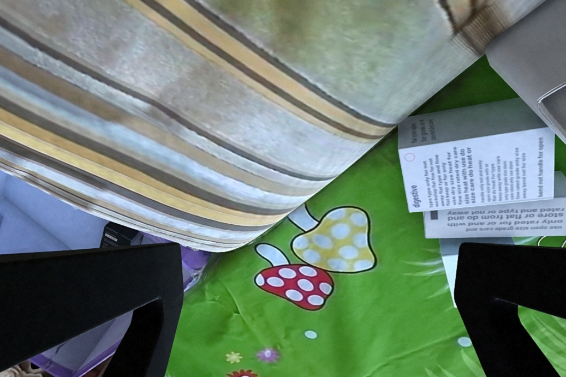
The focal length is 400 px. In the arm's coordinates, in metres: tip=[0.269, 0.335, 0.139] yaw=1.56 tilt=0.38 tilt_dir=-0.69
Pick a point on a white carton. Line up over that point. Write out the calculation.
White carton: pixel (481, 150)
Where the gripper would land: (358, 111)
Gap right in the picture ≈ 0.056 m
Gap up in the picture ≈ -0.018 m
Picture right, in the arm's axes = (cos(yaw), sin(yaw)) = (cos(1.56), sin(1.56)) = (0.011, 1.000)
Picture up, in the arm's axes = (-sin(yaw), cos(yaw)) = (-1.000, 0.011)
Move = gap right · picture right + gap up · picture up = 0.056 · (0.011, 1.000) + (-0.018) · (-1.000, 0.011) = (0.019, 0.056) m
New position = tip + move = (0.269, 0.335) + (0.019, 0.056) = (0.288, 0.391) m
Length of the move = √(0.019² + 0.056²) = 0.059 m
Lined up before moving (within 0.02 m)? 0.059 ≥ 0.02, so no
